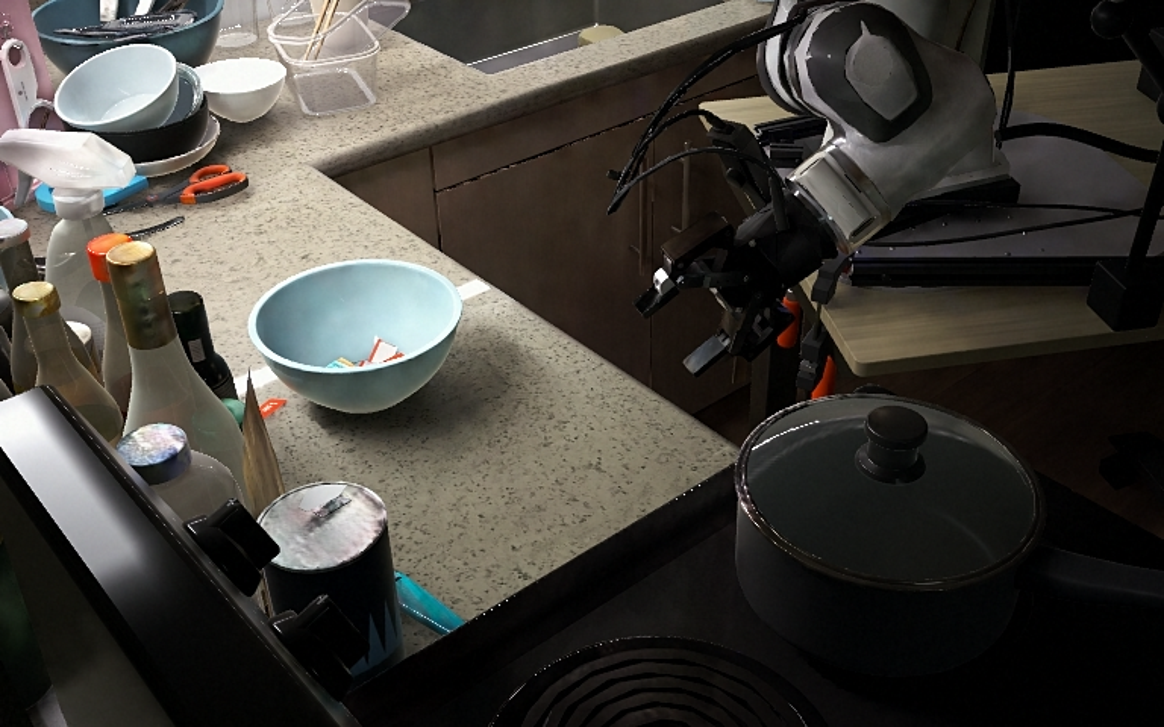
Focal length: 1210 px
Q1. For the light blue bowl at (x=409, y=312), is its width over 400 mm?
A: Yes
B: No
A1. B: No

Q2. Could you figure out which of the light blue bowl at (x=409, y=312) and the small light blue bowl at (x=106, y=78) is farther away?
A: the light blue bowl
B: the small light blue bowl
A2. B: the small light blue bowl

